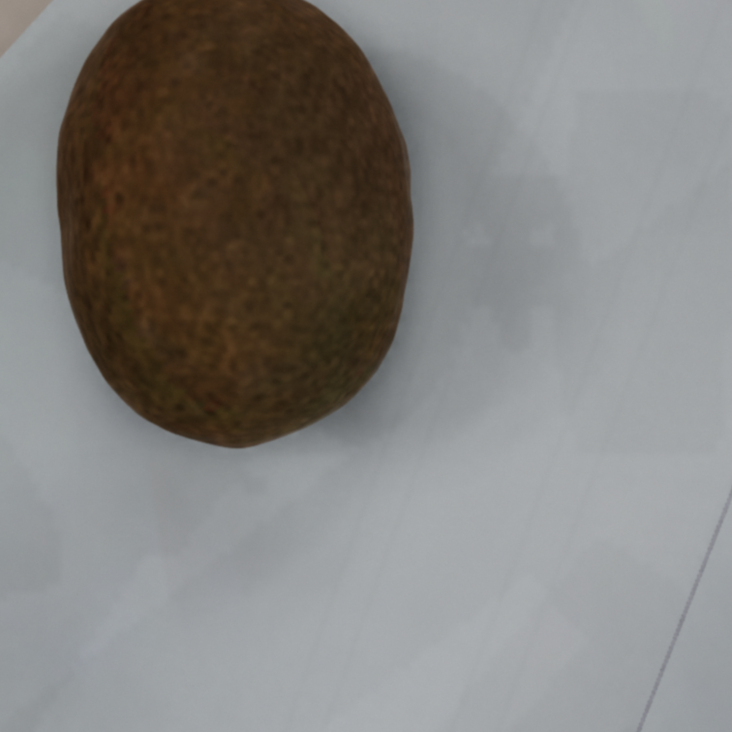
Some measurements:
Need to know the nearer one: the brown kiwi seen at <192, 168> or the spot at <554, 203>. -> the brown kiwi seen at <192, 168>
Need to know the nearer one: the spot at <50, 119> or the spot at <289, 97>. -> the spot at <289, 97>
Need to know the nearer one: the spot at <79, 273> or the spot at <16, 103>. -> the spot at <79, 273>
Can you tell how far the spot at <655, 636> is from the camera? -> about 20.3 centimetres
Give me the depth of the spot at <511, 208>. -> about 19.3 centimetres
